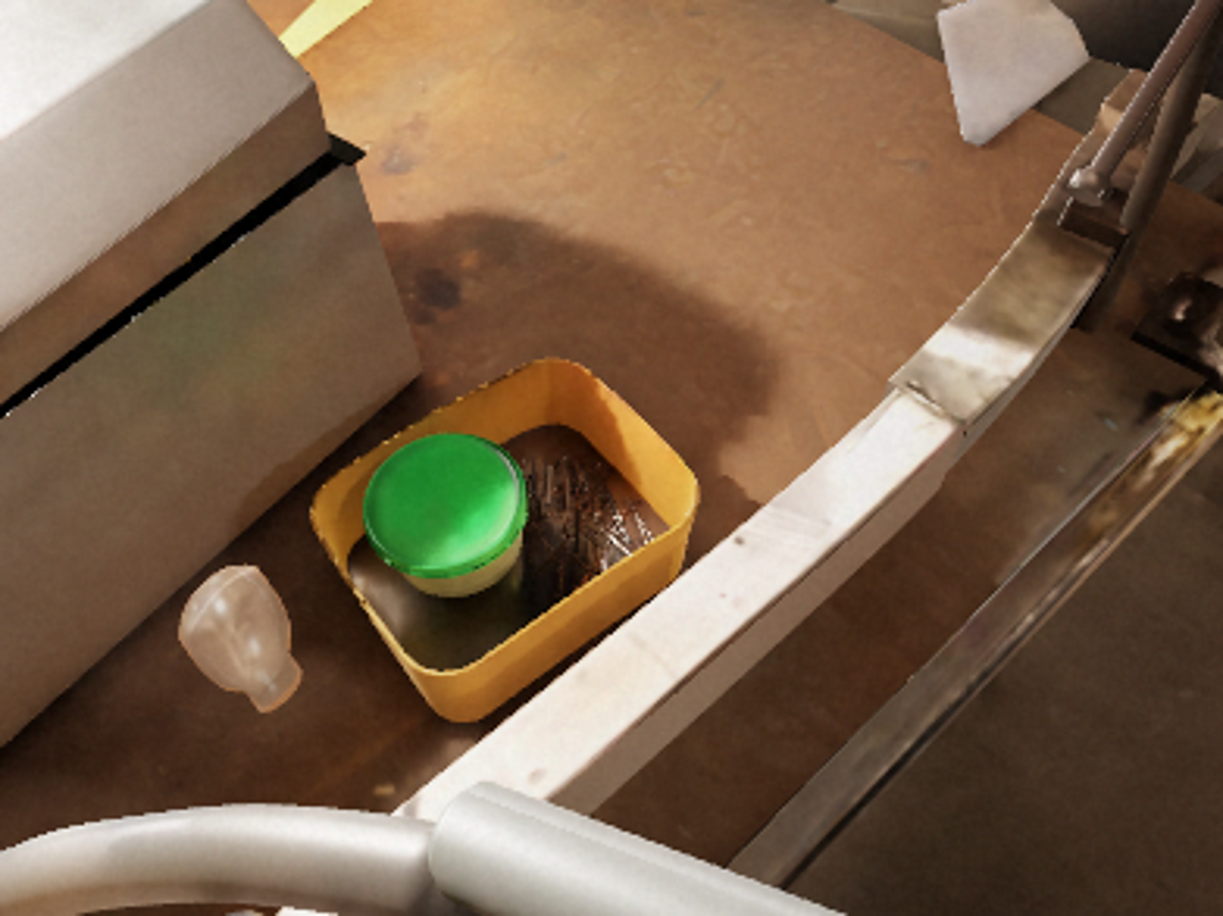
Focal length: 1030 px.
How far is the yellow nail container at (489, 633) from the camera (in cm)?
61.2
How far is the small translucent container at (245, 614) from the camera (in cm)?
58.2
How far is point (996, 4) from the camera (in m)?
0.955
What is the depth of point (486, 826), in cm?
31.9
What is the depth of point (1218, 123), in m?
0.852
